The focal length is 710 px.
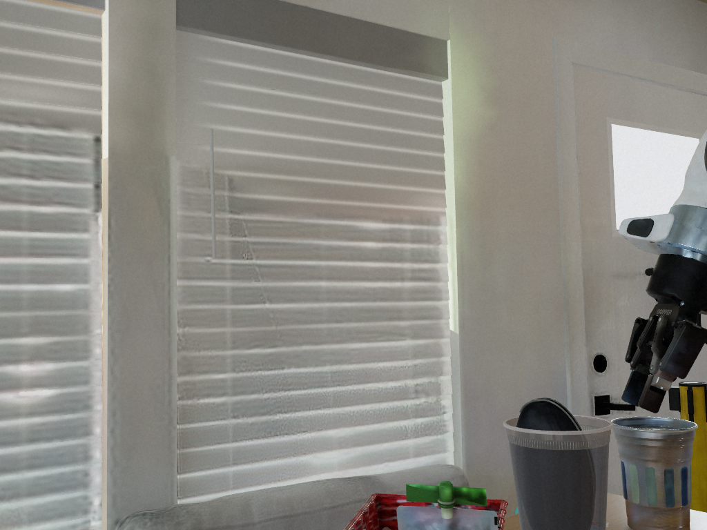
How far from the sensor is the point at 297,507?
1601 mm

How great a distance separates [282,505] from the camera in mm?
1587

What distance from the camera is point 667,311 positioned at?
2.632 ft

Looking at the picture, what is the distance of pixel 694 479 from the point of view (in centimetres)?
187.2

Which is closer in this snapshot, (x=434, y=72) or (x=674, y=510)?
(x=674, y=510)

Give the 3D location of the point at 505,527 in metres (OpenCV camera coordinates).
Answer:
(0.185, 0.320, 0.867)

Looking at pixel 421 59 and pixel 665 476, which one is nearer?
pixel 665 476

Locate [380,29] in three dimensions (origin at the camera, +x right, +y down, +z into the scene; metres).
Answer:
(0.080, -0.691, 2.085)

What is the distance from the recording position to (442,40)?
2211 millimetres

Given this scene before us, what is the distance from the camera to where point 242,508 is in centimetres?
154.9

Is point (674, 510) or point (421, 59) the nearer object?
point (674, 510)

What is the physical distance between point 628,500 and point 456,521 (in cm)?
37.1

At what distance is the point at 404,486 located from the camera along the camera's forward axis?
175.3 centimetres

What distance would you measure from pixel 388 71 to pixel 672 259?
1475 millimetres

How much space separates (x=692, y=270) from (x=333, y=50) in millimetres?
1424

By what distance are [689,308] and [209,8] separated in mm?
1437

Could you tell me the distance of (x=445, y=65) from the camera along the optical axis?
7.258ft
